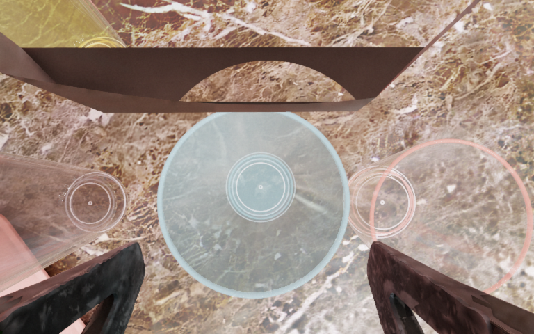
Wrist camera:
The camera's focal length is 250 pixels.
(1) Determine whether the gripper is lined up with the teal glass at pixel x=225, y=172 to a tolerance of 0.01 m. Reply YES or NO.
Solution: NO.
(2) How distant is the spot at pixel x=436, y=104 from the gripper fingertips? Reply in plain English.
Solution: Looks like 0.213 m.
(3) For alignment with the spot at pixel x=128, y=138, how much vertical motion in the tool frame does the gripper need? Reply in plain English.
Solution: Nudge it 0.010 m up.
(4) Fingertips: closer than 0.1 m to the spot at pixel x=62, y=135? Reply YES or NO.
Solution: NO.
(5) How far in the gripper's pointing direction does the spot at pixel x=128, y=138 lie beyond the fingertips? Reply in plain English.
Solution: Still 0.133 m.
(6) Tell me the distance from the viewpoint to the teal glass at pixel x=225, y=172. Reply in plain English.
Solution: It's roughly 0.194 m from the lens.
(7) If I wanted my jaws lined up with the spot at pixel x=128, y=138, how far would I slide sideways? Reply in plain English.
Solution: Probably 0.116 m left.
